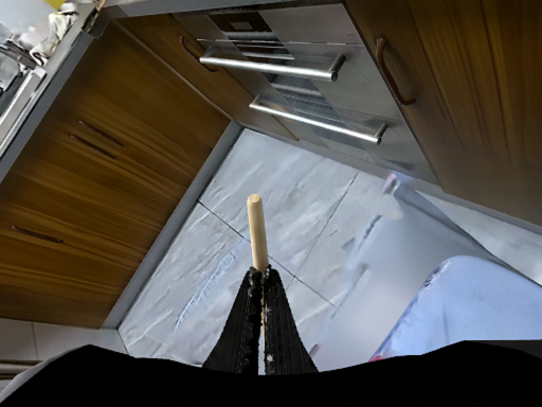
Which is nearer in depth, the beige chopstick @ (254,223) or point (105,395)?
point (105,395)
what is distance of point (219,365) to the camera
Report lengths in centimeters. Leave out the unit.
7.7
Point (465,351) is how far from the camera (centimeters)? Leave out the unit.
1.5
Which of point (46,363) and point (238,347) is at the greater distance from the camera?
point (238,347)
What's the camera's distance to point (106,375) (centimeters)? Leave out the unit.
1.6
